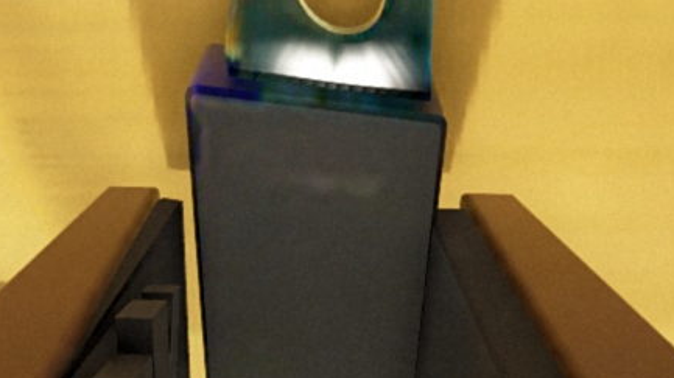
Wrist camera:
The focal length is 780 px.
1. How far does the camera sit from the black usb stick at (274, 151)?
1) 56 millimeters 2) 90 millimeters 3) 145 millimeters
1
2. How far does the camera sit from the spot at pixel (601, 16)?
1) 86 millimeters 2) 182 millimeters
1
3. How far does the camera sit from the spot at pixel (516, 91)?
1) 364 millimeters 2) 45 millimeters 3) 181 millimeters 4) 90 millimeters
4
